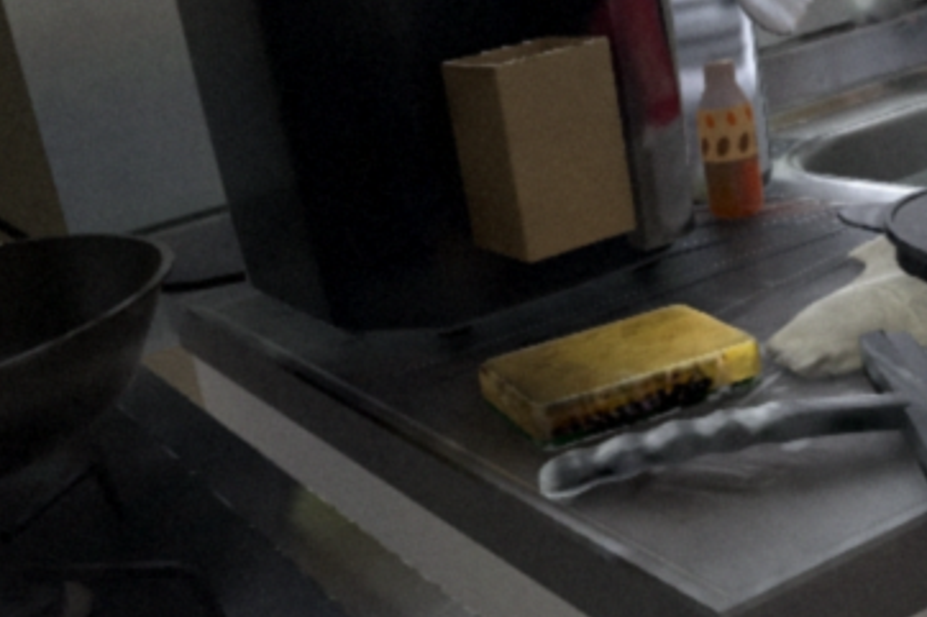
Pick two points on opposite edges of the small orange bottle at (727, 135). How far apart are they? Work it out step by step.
Actual size: about 9.0 cm
Opposite edges: (718, 61), (737, 217)
Size in the image = sqrt((737 - 718)^2 + (217 - 61)^2) = 157 px
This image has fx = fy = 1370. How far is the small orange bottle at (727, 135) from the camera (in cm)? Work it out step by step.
Distance from the camera = focal length * actual size / size in the image = 1370 * 9.0 / 157 = 78.5 cm
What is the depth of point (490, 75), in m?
0.584
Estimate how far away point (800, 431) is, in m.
0.478
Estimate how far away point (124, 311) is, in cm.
55.1
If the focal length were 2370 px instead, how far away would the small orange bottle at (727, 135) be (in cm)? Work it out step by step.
Distance from the camera = focal length * actual size / size in the image = 2370 * 9.0 / 157 = 135.9 cm
